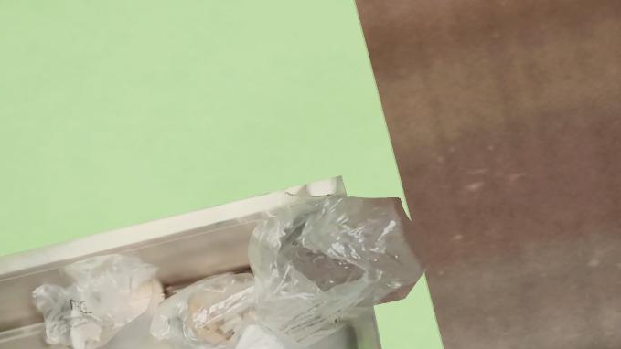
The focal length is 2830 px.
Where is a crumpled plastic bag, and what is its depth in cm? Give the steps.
Position in the image: (121, 287)
Endpoints: (47, 336), (132, 264)
Size in the image = √((132 − 47)² + (336 − 264)²) = 111 px
Physical size ≈ 18.0 cm
Distance from the camera = focal length × physical size / size in the image = 2830 × 18.0 / 111 = 458.9 cm
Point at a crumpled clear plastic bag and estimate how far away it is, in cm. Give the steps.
Position in the image: (358, 250)
Endpoints: (251, 300), (411, 221)
Size in the image = √((411 − 251)² + (300 − 221)²) = 178 px
Physical size ≈ 28.5 cm
Distance from the camera = focal length × physical size / size in the image = 2830 × 28.5 / 178 = 453.1 cm
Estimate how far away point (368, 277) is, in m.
4.45
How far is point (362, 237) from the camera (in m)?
4.43
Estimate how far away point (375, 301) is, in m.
4.50
